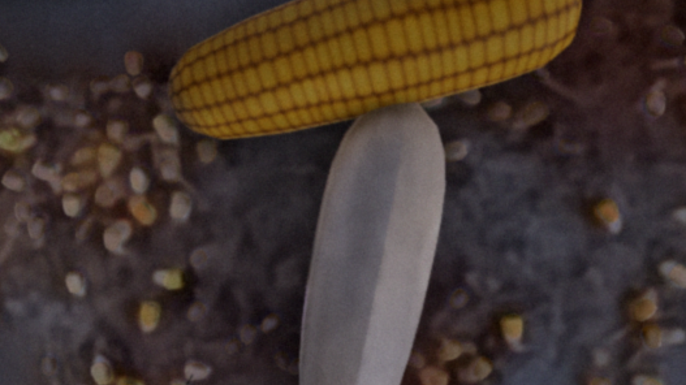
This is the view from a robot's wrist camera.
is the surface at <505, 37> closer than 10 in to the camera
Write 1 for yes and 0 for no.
1

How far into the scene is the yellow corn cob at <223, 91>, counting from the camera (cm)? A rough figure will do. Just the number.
15

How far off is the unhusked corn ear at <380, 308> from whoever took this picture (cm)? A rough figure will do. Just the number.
15

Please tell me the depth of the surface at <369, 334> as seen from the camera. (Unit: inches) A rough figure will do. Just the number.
6

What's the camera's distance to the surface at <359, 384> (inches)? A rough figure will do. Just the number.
6

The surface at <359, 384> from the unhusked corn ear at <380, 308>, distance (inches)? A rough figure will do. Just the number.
1

